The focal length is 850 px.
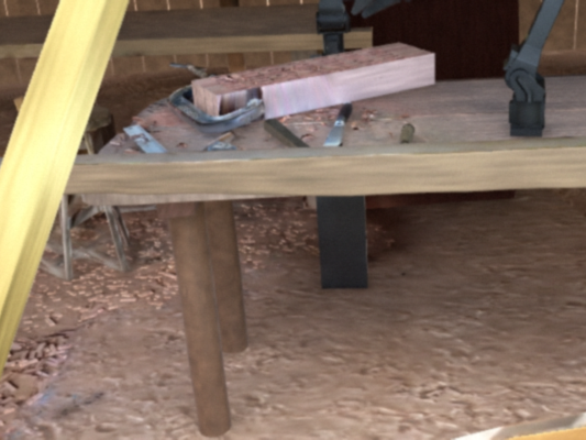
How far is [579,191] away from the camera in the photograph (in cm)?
312.8

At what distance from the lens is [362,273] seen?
8.369ft

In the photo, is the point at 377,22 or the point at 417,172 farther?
the point at 377,22

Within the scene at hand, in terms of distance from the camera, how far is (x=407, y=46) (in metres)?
2.106

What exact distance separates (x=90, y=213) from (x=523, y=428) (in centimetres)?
177.5

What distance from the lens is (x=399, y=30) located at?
9.527 ft

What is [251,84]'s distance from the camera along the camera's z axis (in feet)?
6.185

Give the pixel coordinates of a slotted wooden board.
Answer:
(416, 68)

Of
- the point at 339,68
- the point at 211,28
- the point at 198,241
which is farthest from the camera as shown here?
the point at 211,28

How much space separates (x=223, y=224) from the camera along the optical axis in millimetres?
2129

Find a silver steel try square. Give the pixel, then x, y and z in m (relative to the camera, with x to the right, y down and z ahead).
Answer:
(151, 146), at (-0.292, -0.150, 1.751)

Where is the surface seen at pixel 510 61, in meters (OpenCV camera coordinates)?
(0.415, -0.303, 1.613)

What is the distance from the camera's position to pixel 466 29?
289.4cm

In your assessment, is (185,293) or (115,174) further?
(185,293)

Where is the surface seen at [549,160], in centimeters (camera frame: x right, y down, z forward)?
(40.0, -9.3, 131.9)

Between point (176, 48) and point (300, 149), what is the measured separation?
5.543ft

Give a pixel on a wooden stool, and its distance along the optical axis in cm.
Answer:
[66, 220], 270.9 cm

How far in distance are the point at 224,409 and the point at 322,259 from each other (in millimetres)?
710

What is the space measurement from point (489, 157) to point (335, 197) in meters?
1.145

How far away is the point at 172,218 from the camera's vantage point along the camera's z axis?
1.749 metres

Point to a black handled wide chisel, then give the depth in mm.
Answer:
[341,118], 1806 mm
